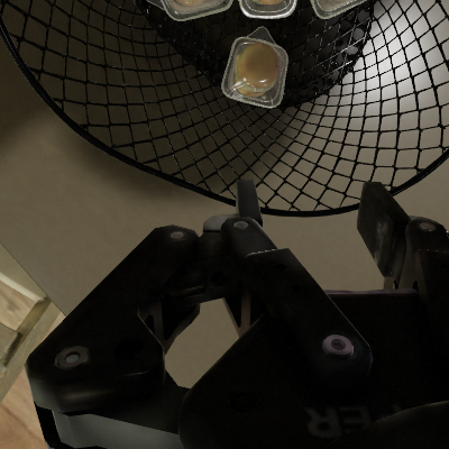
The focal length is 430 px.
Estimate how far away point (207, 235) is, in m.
0.133
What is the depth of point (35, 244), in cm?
32.0
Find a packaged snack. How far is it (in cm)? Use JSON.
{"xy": [252, 56], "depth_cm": 23.6}
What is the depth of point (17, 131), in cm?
27.7
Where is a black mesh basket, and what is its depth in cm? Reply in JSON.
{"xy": [124, 158], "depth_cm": 18.2}
